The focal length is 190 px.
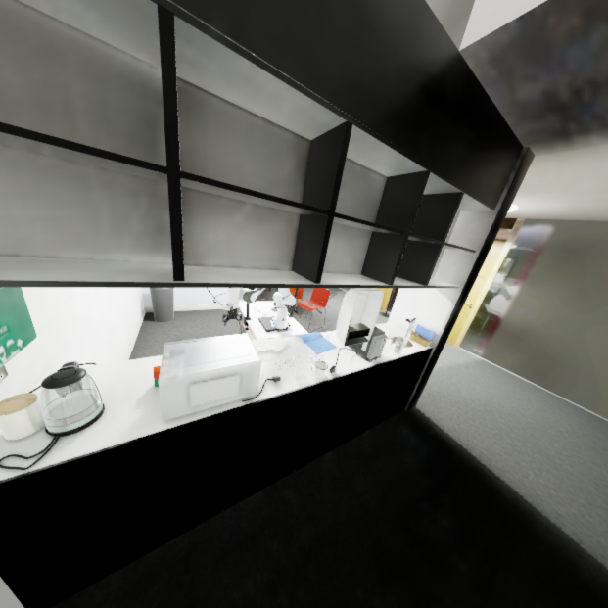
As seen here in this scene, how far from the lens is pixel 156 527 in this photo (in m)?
1.051

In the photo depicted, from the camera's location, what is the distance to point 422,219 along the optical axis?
59.41 inches

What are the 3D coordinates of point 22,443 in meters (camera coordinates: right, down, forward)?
(-1.060, 0.523, 0.737)

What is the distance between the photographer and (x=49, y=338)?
104.5 centimetres

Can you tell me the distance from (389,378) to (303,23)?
212.8 centimetres

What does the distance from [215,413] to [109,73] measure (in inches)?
53.04

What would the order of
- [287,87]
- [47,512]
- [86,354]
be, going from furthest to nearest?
[86,354] > [47,512] > [287,87]

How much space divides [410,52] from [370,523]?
102.84 inches

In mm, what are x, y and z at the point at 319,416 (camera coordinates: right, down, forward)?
(118, 839, 1451)

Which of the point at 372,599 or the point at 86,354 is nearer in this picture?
the point at 372,599

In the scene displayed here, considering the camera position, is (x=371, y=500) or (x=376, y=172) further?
(x=371, y=500)

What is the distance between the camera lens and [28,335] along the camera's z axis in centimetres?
79.4

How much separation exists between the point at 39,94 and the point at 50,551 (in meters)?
1.668

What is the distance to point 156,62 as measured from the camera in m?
0.613

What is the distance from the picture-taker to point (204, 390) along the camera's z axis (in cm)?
90.5

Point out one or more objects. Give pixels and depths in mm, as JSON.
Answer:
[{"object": "jar", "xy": [20, 427], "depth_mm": 735}, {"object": "kettle", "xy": [70, 393], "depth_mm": 751}, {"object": "blue cloth", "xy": [315, 341], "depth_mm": 1782}]

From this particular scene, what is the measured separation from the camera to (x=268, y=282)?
862 millimetres

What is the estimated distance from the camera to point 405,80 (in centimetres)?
79.5
